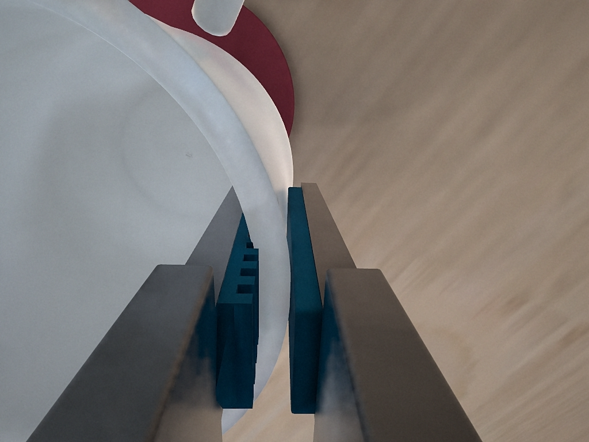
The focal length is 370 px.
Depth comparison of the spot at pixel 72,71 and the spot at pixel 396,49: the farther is the spot at pixel 396,49.
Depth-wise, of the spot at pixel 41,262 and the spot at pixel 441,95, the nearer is the spot at pixel 41,262.
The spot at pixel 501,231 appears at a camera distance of 7.6 inches.
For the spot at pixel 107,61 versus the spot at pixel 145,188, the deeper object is the spot at pixel 145,188.
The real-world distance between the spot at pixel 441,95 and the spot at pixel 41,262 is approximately 6.7 inches.
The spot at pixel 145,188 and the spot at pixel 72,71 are 2.0 inches apart.
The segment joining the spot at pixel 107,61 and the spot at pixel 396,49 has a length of 4.6 inches.
